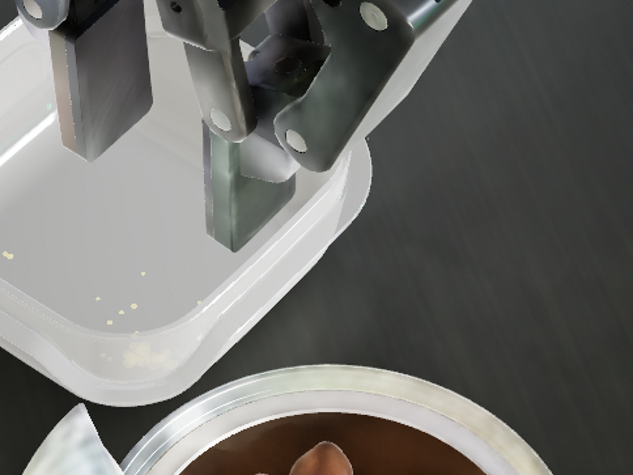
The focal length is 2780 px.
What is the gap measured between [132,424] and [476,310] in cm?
7.9

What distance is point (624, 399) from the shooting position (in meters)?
0.58

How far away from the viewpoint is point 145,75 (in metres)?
0.58

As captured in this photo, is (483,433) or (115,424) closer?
(483,433)

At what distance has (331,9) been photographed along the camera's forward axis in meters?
0.48

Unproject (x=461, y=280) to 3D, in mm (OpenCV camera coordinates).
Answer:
(31, 9, 599)

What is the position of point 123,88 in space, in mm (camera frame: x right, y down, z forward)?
(-40, -31, 579)

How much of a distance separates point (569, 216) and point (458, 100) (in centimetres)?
4.2

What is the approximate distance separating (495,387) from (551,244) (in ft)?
0.14

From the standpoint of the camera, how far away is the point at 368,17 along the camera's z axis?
47.9cm

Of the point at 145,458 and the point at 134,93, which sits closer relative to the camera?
the point at 145,458

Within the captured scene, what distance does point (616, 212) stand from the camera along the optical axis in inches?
24.11

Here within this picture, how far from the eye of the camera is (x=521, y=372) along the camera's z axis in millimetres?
583

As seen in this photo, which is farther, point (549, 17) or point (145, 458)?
point (549, 17)

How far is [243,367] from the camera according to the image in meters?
0.58

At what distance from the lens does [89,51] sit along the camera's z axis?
0.56m

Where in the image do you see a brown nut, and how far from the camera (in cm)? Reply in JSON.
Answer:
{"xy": [317, 471], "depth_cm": 50.6}

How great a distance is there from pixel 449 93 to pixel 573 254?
5.4 cm
